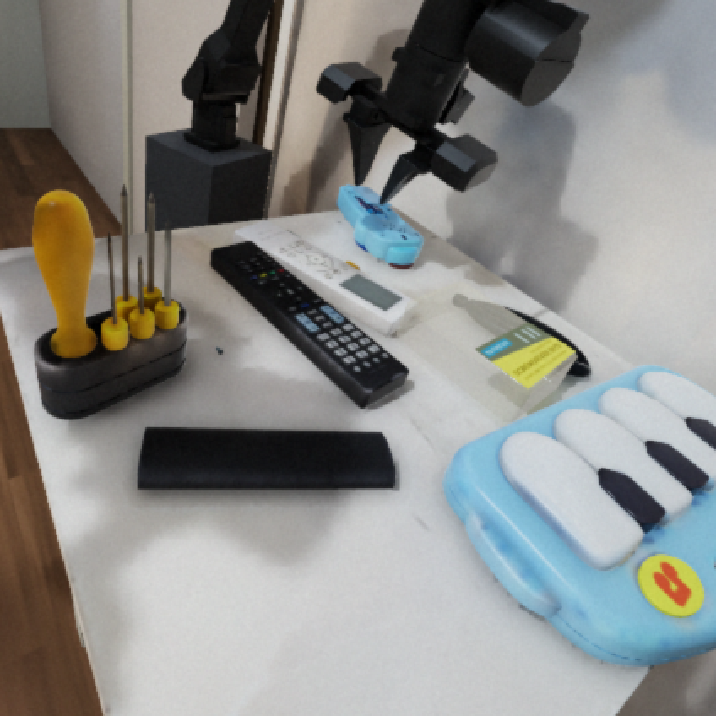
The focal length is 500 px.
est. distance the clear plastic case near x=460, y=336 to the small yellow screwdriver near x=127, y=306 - 10 in
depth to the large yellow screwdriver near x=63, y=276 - 9 in
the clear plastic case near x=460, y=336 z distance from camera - 16 in
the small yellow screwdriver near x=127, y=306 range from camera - 12 in
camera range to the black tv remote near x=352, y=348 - 15 in
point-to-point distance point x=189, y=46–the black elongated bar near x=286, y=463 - 42 in
